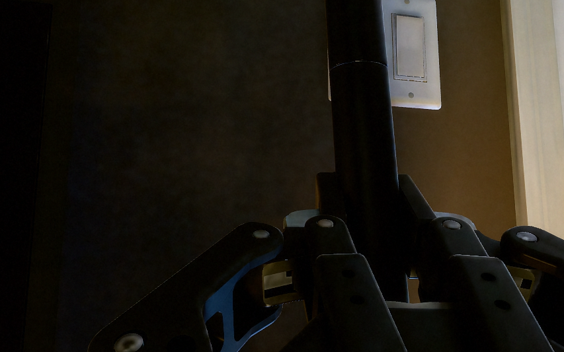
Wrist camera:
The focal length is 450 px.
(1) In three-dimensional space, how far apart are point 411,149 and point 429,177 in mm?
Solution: Approximately 31 millimeters.
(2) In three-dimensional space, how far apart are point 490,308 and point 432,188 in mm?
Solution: Approximately 350 millimeters.
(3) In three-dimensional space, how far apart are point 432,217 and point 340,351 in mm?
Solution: Approximately 69 millimeters.
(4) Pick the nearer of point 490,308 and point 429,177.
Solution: Point 490,308.
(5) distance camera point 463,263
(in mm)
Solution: Approximately 102 millimeters.
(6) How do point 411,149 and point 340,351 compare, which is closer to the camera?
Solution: Point 340,351.
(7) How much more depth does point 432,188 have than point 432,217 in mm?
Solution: Approximately 288 millimeters.
